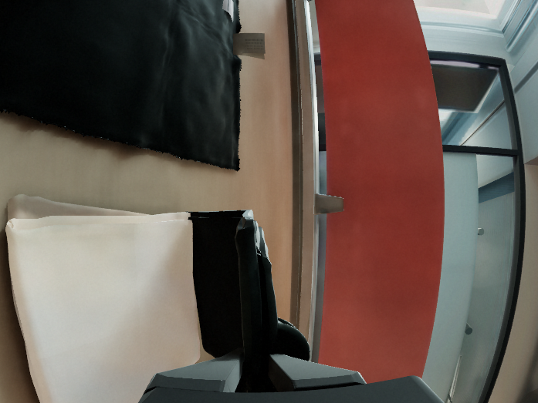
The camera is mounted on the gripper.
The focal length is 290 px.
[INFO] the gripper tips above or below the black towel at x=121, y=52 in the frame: below
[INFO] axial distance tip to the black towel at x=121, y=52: 39 millimetres
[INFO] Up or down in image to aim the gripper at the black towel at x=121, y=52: up
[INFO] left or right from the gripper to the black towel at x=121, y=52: left
